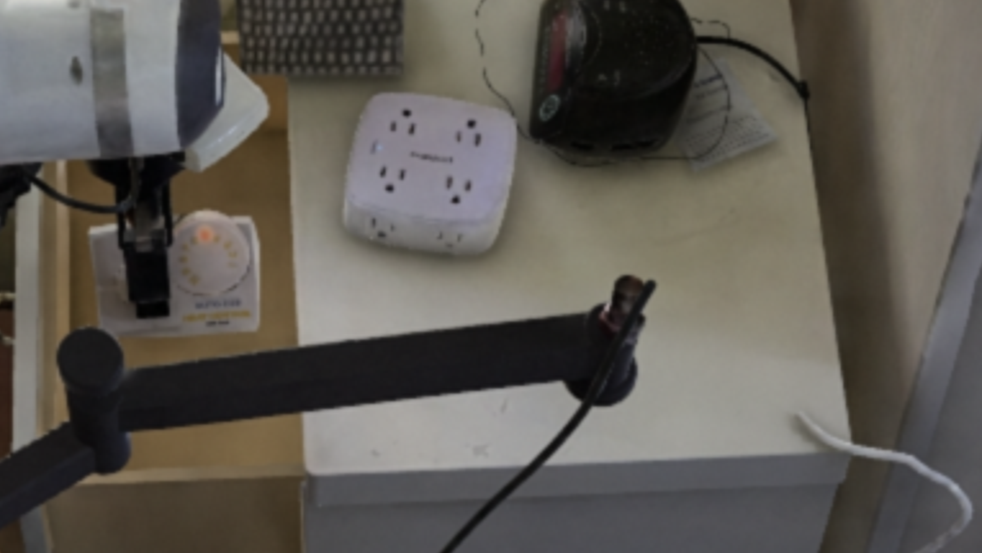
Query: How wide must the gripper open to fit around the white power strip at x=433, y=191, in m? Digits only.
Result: 0.11
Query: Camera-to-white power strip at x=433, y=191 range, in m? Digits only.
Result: 2.01
